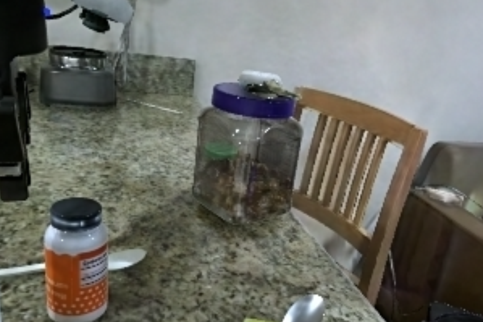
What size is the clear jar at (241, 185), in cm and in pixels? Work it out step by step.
Real span ≈ 14.5 cm
Opposite edges: (236, 224), (251, 116)
Span in pixels = √((251 − 236)² + (224 − 116)²) = 109 px
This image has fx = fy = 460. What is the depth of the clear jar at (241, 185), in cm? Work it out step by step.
Distance from the camera = focal length × real span / span in pixels = 460 × 14.5 / 109 = 61.2 cm
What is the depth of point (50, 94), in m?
1.008
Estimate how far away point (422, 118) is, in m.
1.713
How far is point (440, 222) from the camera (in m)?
1.551
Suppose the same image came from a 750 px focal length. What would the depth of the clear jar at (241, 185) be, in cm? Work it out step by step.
Distance from the camera = focal length × real span / span in pixels = 750 × 14.5 / 109 = 99.8 cm
